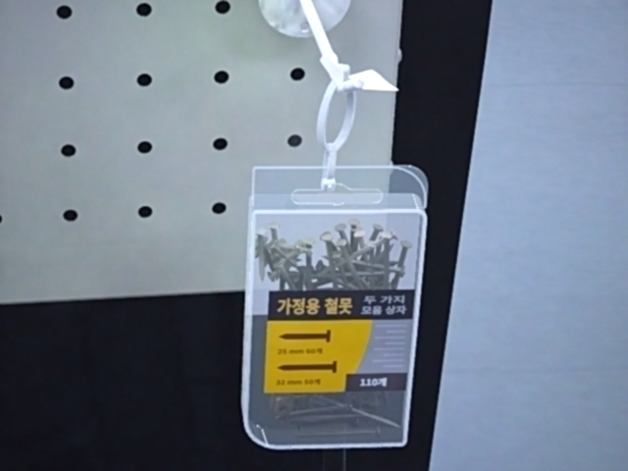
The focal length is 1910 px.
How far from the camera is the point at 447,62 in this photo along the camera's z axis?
2.645ft

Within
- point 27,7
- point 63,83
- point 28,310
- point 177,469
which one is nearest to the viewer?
point 27,7

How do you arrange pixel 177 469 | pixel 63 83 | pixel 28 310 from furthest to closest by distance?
pixel 177 469 > pixel 28 310 > pixel 63 83

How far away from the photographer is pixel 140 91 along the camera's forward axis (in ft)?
2.356

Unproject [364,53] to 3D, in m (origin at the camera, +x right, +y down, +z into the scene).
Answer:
(0.019, -0.069, 0.725)

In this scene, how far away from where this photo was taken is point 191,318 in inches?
33.73

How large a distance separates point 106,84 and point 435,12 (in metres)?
0.154

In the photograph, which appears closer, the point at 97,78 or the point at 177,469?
the point at 97,78

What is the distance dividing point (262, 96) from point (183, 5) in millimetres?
50

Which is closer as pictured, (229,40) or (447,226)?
(229,40)

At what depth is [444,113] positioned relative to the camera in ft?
2.686

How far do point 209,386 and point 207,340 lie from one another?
25 mm

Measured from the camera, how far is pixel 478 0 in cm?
79.3

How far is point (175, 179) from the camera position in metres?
0.741

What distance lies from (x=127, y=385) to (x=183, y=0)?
0.763ft

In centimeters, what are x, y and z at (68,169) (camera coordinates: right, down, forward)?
(-9.4, -2.5, 73.1)

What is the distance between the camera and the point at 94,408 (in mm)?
875

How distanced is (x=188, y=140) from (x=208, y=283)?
0.219 ft

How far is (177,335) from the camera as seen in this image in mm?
860

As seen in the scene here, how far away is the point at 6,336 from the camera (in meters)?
0.849

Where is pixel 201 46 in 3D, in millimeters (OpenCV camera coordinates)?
(-42, -70, 712)

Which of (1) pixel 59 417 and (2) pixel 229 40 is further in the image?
(1) pixel 59 417

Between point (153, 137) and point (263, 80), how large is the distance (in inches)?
1.87
